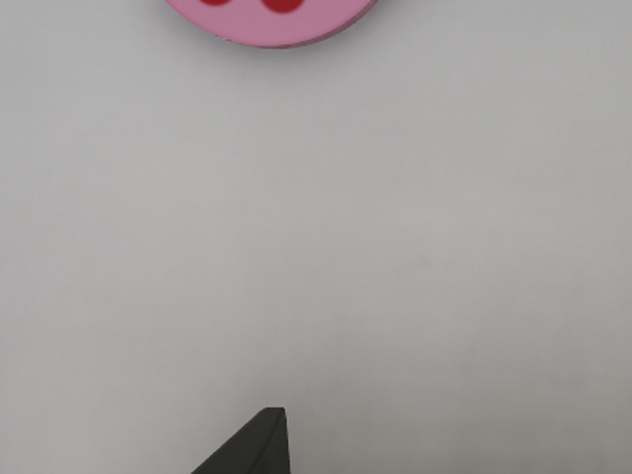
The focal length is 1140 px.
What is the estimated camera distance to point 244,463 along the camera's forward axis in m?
0.129

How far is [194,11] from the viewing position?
0.659 feet

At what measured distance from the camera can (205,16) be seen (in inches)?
7.90

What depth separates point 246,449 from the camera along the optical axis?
0.441 feet

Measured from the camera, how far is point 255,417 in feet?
0.484

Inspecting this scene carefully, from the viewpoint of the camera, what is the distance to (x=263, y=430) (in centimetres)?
14.2

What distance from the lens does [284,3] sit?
19.9cm
